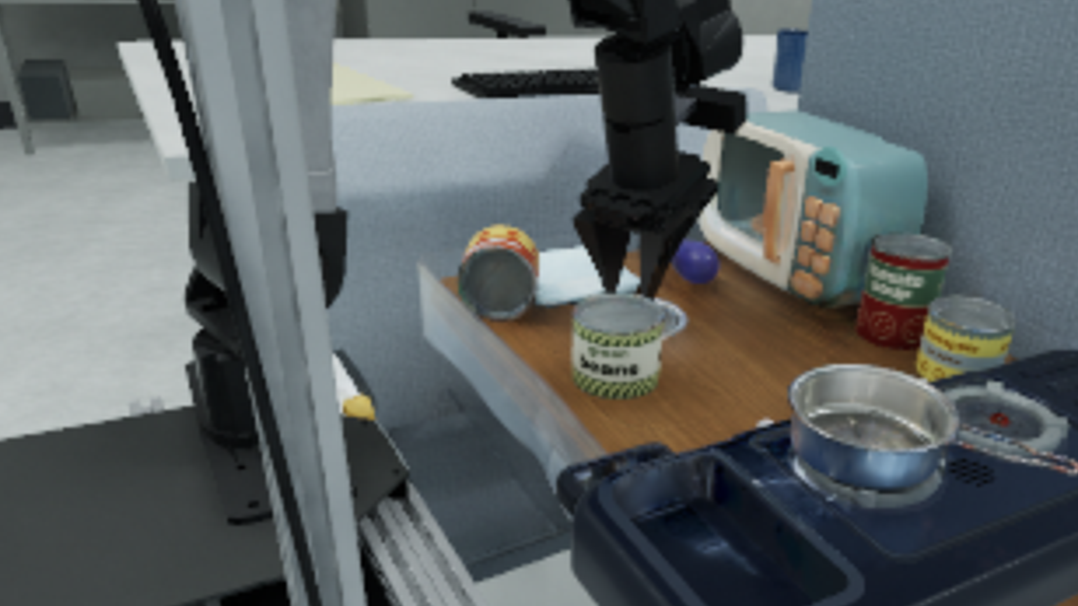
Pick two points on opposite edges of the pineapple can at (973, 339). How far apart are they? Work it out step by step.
Physical span ≈ 6.7 cm
Edges: (921, 339), (1011, 339)
Span in pixels = 1011 - 921 = 90 px
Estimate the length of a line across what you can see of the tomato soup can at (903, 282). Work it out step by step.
Physical span ≈ 10.4 cm
Edges: (887, 346), (915, 235)
Span in pixels = √((915 - 887)² + (346 - 235)²) = 114 px
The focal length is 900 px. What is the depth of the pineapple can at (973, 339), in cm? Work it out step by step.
Depth = focal length × physical span / span in pixels = 900 × 6.7 / 90 = 67.0 cm
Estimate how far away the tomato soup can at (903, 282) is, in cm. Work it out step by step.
Depth = focal length × physical span / span in pixels = 900 × 10.4 / 114 = 82.1 cm
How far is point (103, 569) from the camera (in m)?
0.445
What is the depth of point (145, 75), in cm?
133.1
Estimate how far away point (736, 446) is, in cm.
54.2
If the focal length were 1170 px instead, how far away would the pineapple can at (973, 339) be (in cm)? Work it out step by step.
Depth = focal length × physical span / span in pixels = 1170 × 6.7 / 90 = 87.1 cm
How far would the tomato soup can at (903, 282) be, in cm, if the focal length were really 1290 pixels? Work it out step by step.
Depth = focal length × physical span / span in pixels = 1290 × 10.4 / 114 = 117.7 cm
